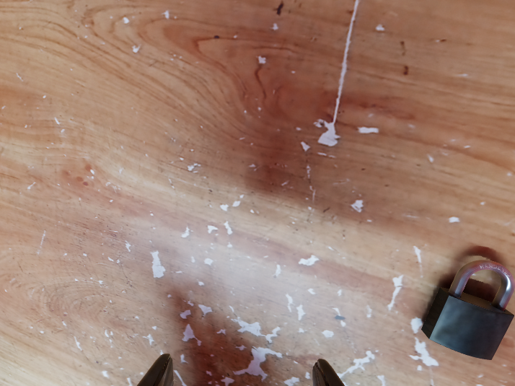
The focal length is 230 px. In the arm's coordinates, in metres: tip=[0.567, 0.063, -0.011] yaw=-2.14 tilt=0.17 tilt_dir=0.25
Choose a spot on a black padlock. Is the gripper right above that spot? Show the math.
Black padlock: at (477, 339)
Spot straight below the gripper: (256, 274)
Error right in the image ≈ 0.116 m
Error up in the image ≈ -0.015 m
Image right, in the arm's axes = (cos(yaw), sin(yaw)) = (cos(-2.14), sin(-2.14)) = (-0.539, -0.842)
Image up, in the arm's axes = (-sin(yaw), cos(yaw)) = (0.842, -0.539)
Move = error right * image right + error up * image up = 0.116 * (-0.539, -0.842) + (-0.015) * (0.842, -0.539) = (-0.075, -0.090) m
Goal = tip + move = (0.567, 0.063) + (-0.075, -0.090) = (0.492, -0.027) m
Length of the move = sqrt((-0.075)^2 + (-0.090)^2) = 0.117 m
Lined up (within 0.02 m)? 0.117 >= 0.02, so no
